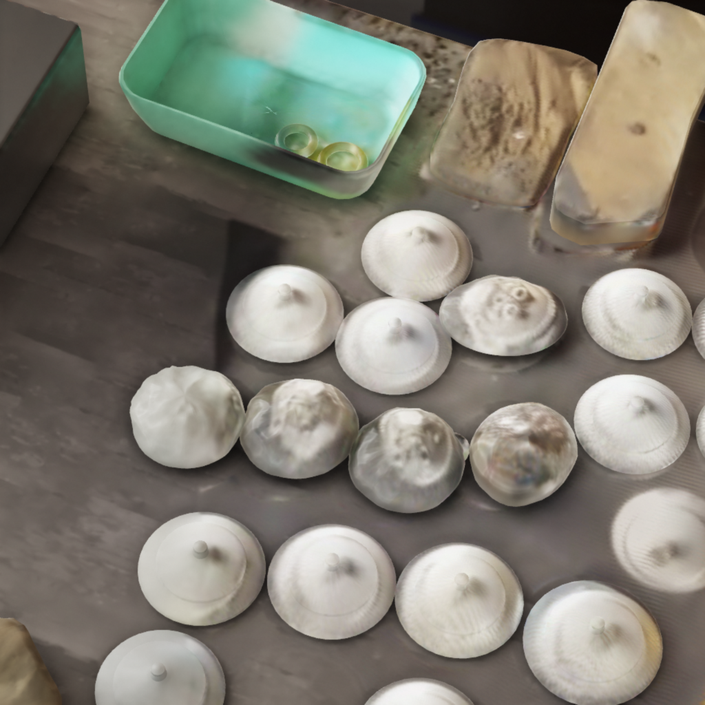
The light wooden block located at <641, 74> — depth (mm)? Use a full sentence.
The image puts the light wooden block located at <641, 74> at a depth of 625 millimeters.

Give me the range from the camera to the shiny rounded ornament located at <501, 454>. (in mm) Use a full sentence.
Measured from the camera, the shiny rounded ornament located at <501, 454> is 550 millimeters away.

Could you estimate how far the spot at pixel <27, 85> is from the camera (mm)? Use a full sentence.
The spot at pixel <27, 85> appears at a camera distance of 586 millimeters.

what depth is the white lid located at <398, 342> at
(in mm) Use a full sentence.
The distance from the camera to the white lid located at <398, 342> comes out to 576 millimeters.

